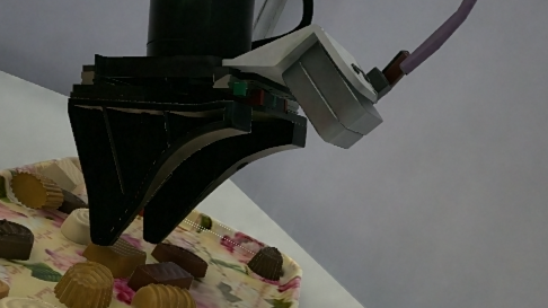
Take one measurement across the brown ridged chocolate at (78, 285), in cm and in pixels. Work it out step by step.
True span ≈ 2.7 cm
Opposite edges: (58, 282), (112, 291)
Apparent span = √((112 − 58)² + (291 − 282)²) = 55 px
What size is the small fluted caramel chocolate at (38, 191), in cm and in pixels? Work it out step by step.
True span ≈ 3.4 cm
Opposite edges: (10, 185), (63, 197)
Apparent span = √((63 − 10)² + (197 − 185)²) = 54 px
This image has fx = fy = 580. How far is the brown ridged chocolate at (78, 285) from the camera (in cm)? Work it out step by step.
Depth = focal length × true span ÷ apparent span = 580 × 2.7 ÷ 55 = 28.5 cm
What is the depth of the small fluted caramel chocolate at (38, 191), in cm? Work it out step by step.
Depth = focal length × true span ÷ apparent span = 580 × 3.4 ÷ 54 = 36.5 cm
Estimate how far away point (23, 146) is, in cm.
50.4
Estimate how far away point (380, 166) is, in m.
0.64
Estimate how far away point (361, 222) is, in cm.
64.1
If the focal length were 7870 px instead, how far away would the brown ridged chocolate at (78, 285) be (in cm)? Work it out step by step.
Depth = focal length × true span ÷ apparent span = 7870 × 2.7 ÷ 55 = 386.3 cm
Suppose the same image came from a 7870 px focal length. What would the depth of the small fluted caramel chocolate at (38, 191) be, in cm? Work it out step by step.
Depth = focal length × true span ÷ apparent span = 7870 × 3.4 ÷ 54 = 495.5 cm
